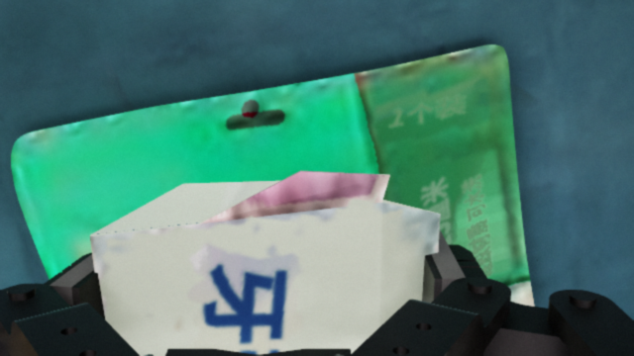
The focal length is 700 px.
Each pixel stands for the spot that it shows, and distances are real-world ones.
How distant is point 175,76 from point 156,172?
34 mm

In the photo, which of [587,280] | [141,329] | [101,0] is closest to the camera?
[141,329]

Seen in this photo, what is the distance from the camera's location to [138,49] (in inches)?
9.30

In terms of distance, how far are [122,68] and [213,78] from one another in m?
0.03

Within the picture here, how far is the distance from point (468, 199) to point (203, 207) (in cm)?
11.3

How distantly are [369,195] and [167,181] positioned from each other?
0.371 feet

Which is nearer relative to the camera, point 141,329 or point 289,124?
point 141,329

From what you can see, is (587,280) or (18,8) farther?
(587,280)

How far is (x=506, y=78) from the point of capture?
0.762 feet

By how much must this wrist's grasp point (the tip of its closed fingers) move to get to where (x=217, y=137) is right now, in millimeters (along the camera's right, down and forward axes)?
(-24, -36, 53)

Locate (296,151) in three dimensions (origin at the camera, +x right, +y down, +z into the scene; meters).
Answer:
(-0.007, -0.009, 0.238)

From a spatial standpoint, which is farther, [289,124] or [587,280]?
[587,280]

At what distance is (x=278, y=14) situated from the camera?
23.3 centimetres

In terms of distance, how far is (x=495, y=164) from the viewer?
9.40 inches

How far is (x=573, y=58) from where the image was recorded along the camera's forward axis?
23.8 cm

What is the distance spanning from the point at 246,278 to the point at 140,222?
0.03 meters

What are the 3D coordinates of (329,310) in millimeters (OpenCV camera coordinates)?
(3, 29, 154)

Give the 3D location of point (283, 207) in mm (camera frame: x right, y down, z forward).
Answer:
(-7, 6, 146)

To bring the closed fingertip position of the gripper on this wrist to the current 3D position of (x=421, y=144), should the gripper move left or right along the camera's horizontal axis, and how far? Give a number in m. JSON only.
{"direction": "right", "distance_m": 0.045}

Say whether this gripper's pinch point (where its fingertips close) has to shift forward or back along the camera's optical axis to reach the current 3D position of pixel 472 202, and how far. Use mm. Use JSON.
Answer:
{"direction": "forward", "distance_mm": 57}

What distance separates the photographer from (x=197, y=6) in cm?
23.3

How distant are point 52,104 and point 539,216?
0.580ft

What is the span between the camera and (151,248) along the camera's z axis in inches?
5.78

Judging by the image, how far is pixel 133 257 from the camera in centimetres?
14.7

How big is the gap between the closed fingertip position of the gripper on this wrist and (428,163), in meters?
0.08

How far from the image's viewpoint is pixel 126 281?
14.9 centimetres

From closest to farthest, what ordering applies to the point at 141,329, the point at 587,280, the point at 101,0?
the point at 141,329, the point at 101,0, the point at 587,280
